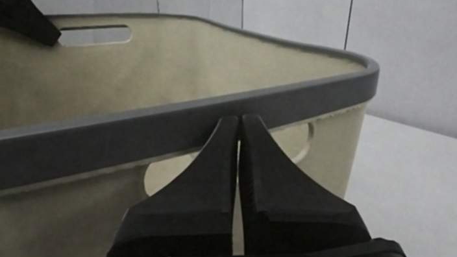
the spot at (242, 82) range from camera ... 14.0 in
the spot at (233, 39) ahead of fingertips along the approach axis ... 9.5 in
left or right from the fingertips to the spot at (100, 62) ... left
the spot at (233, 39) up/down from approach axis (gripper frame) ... 1.4 in down
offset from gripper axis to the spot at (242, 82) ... 0.1 in to the right, 3.0 in down
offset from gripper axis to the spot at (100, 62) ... 7.1 in to the left, 3.3 in down
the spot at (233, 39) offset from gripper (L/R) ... 0.3 in to the left
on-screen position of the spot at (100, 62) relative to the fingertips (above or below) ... above
